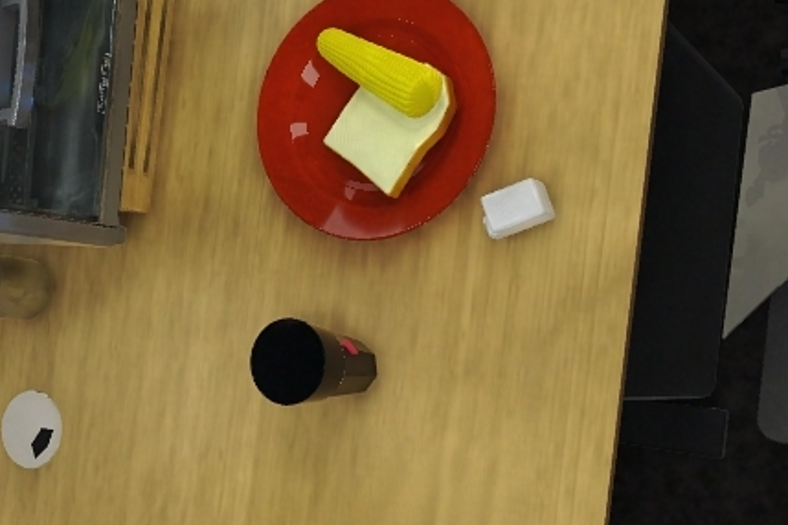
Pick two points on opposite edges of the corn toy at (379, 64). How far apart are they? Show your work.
Actual span ≈ 4.3 cm
Endpoints: (365, 89), (389, 49)
Span in the image = √((389 − 365)² + (89 − 49)²) = 47 px
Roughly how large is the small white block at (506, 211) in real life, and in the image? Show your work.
Actual span ≈ 6.2 cm
Endpoints: (483, 220), (546, 196)
Span in the image = √((546 − 483)² + (220 − 196)²) = 67 px
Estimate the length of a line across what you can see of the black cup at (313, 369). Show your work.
Actual span ≈ 7.0 cm
Endpoints: (313, 323), (313, 402)
Span in the image = 402 − 323 = 79 px
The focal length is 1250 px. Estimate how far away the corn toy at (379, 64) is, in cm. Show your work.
Depth = focal length × actual span ÷ span in the image = 1250 × 4.3 ÷ 47 = 114.4 cm
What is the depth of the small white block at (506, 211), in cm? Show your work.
Depth = focal length × actual span ÷ span in the image = 1250 × 6.2 ÷ 67 = 115.7 cm
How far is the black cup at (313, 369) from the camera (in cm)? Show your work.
Depth = focal length × actual span ÷ span in the image = 1250 × 7.0 ÷ 79 = 110.8 cm
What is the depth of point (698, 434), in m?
1.79
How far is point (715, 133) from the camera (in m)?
1.67
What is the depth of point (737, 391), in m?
1.80
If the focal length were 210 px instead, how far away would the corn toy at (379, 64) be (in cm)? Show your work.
Depth = focal length × actual span ÷ span in the image = 210 × 4.3 ÷ 47 = 19.2 cm
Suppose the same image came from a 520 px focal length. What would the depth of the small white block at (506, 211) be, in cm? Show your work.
Depth = focal length × actual span ÷ span in the image = 520 × 6.2 ÷ 67 = 48.1 cm
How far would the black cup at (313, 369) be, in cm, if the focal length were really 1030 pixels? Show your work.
Depth = focal length × actual span ÷ span in the image = 1030 × 7.0 ÷ 79 = 91.3 cm
